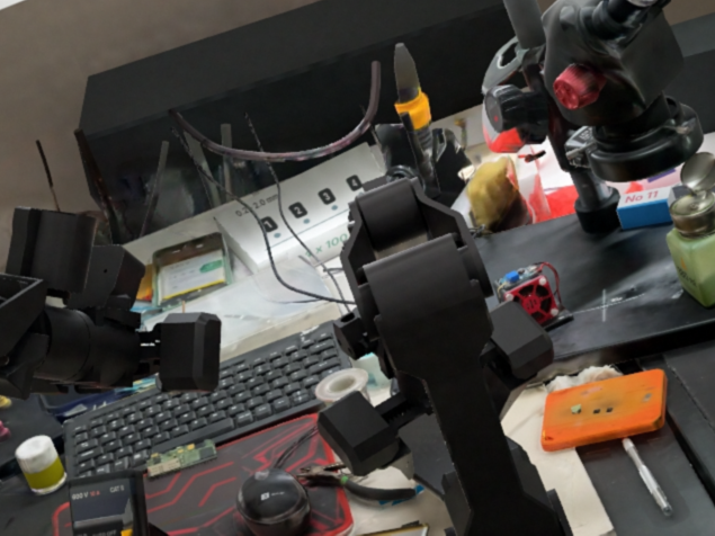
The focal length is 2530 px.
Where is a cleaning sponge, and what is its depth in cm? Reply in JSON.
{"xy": [500, 176], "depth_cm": 244.3}
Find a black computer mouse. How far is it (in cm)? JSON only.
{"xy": [286, 515], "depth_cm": 206.8}
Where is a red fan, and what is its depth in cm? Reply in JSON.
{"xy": [543, 309], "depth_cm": 221.4}
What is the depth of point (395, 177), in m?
2.44
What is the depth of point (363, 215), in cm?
162.9
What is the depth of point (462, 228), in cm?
158.8
